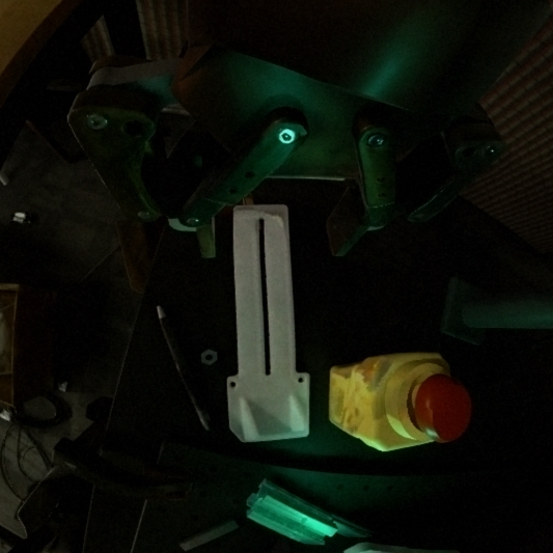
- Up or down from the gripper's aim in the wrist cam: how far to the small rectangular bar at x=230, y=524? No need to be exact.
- Approximately 19 centimeters down.
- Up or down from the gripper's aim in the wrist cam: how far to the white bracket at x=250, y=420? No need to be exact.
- Approximately 10 centimeters down.
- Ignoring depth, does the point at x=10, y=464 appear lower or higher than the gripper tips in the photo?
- In the photo, the point at x=10, y=464 appears lower than the gripper tips.
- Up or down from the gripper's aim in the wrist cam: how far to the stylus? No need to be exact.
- Approximately 7 centimeters down.
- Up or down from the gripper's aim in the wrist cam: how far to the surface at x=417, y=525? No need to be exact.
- Approximately 24 centimeters down.
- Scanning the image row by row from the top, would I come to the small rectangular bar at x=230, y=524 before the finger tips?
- No.
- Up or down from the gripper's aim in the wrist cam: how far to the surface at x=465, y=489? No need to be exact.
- Approximately 21 centimeters down.
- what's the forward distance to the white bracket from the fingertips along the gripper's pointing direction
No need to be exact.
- That'd be 7 centimeters.
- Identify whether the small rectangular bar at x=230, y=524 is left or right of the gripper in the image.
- Confirmed: left.
